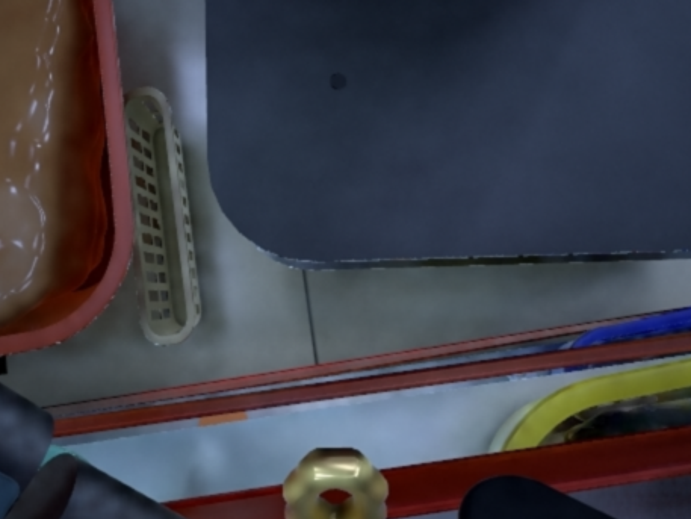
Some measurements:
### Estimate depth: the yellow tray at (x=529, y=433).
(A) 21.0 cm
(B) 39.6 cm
(B) 39.6 cm

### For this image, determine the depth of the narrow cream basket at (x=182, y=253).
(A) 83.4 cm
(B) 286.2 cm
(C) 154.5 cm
(A) 83.4 cm

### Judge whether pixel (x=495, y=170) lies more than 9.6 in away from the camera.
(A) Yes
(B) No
(A) Yes

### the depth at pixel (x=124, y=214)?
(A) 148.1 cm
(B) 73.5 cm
(B) 73.5 cm

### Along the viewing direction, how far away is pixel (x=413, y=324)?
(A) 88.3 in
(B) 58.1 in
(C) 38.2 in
(C) 38.2 in

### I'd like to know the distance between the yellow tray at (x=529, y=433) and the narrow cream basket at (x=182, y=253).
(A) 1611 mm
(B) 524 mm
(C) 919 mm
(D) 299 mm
(B) 524 mm

